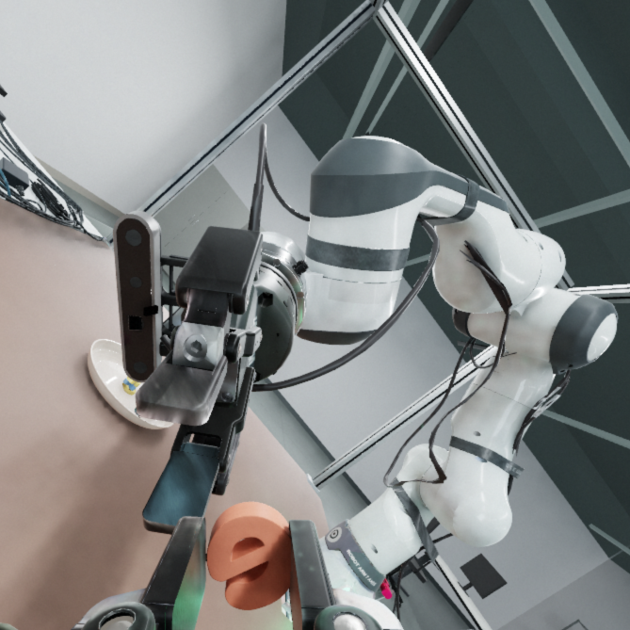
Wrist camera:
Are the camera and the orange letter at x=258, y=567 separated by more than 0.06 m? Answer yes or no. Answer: Yes.
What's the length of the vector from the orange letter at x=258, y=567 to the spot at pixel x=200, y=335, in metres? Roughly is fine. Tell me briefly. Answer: Somewhere around 0.08 m.
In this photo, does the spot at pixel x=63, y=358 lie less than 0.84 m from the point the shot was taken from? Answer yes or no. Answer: Yes.
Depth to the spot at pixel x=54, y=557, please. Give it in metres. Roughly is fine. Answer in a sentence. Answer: That's 0.26 m.
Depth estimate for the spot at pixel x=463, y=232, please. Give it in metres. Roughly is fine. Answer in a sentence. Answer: The depth is 0.45 m.
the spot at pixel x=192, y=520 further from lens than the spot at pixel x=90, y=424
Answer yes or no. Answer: No.
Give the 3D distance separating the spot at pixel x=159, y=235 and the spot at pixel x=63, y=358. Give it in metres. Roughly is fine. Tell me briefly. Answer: About 0.39 m.
